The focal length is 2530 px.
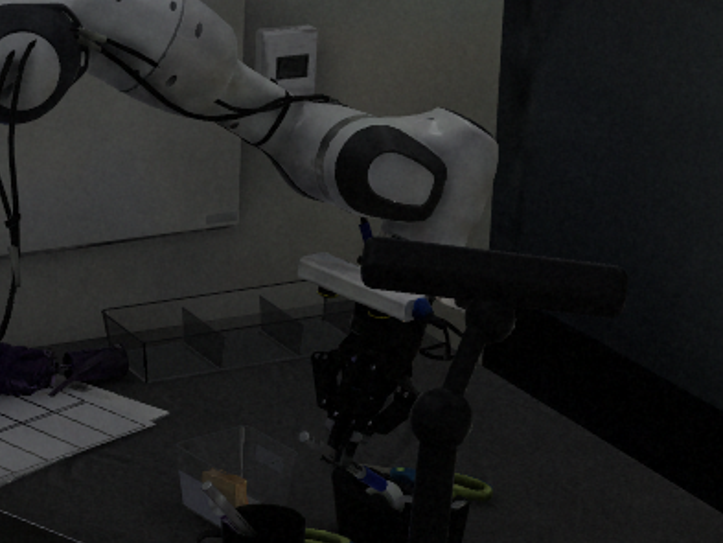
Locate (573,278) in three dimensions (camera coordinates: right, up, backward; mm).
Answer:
(138, -5, -1649)

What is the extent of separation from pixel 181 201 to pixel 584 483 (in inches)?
27.41

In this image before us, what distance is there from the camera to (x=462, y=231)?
8.079ft

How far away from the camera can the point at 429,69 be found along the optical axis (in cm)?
340.5

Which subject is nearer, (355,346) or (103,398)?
(355,346)

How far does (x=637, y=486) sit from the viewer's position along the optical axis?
2.900 metres

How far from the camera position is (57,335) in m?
3.246

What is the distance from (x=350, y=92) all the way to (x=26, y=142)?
1.513 ft

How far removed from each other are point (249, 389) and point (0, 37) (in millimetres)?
1041

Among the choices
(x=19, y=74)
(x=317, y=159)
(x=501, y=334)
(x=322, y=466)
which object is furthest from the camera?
(x=322, y=466)

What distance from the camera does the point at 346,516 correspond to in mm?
2714

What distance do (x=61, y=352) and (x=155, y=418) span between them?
9.79 inches

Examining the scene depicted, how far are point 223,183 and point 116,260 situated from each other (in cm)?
17.3

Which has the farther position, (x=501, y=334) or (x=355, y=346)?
(x=355, y=346)

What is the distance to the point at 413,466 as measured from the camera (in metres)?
2.927

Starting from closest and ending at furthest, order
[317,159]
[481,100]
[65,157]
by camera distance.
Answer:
[317,159] → [65,157] → [481,100]

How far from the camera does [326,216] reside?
3394 mm

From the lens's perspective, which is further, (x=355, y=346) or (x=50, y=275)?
(x=50, y=275)

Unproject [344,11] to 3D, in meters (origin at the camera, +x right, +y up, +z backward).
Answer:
(-0.022, 0.339, -3.312)

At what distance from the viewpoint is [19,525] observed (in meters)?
2.690

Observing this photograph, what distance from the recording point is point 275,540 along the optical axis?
248.3 cm

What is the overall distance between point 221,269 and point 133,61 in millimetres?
1081

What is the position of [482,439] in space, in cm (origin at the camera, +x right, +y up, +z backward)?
(14.4, -19.9, -301.4)
